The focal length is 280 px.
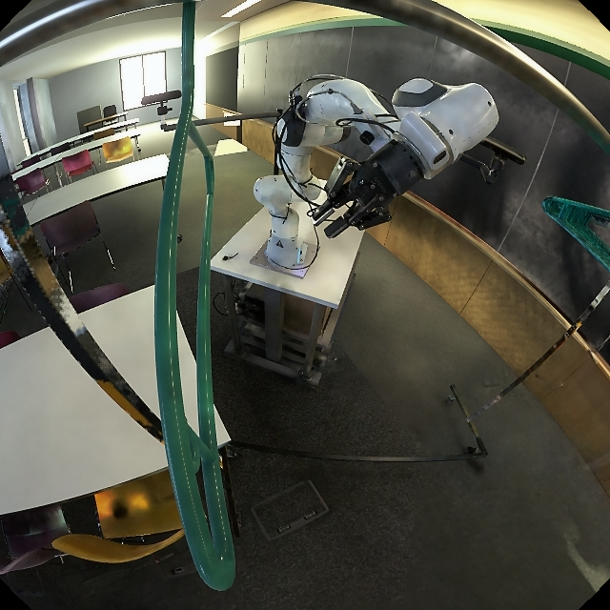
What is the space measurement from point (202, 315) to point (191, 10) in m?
0.205

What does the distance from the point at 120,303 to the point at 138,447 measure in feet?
2.042

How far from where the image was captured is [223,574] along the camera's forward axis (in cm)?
6.1

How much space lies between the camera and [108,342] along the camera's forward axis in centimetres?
86.9

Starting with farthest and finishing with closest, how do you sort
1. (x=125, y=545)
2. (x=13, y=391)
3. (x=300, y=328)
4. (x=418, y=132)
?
(x=300, y=328)
(x=13, y=391)
(x=125, y=545)
(x=418, y=132)

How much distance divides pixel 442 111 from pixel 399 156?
10.0 cm

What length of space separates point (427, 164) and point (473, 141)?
3.53 inches

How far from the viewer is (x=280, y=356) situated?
1677 mm

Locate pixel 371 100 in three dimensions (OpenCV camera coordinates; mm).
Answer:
(145, -446, 492)

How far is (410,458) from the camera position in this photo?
4.008ft

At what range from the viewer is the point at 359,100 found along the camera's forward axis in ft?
1.599

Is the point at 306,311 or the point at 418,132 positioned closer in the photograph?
the point at 418,132

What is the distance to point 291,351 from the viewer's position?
1763 millimetres

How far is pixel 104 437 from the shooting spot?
635 mm

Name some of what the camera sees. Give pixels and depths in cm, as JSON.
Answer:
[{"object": "clothes rack", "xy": [38, 276], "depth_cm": 16.2}, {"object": "green hanger", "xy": [221, 571], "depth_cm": 6.1}]

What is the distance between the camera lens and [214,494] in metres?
0.103

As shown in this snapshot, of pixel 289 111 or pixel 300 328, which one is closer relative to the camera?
pixel 289 111

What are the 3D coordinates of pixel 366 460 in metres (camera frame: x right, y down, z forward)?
(0.301, 0.762, 1.214)
